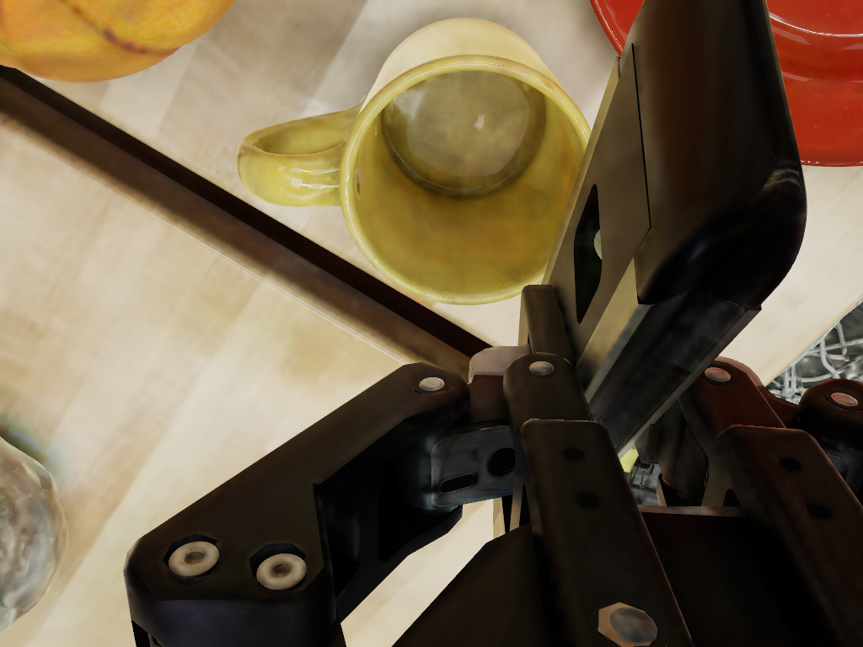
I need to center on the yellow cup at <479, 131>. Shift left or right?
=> Left
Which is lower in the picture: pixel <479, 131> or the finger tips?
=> The finger tips
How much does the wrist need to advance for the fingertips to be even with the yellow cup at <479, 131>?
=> 18.7 cm
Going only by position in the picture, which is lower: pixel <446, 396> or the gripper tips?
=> Pixel <446, 396>
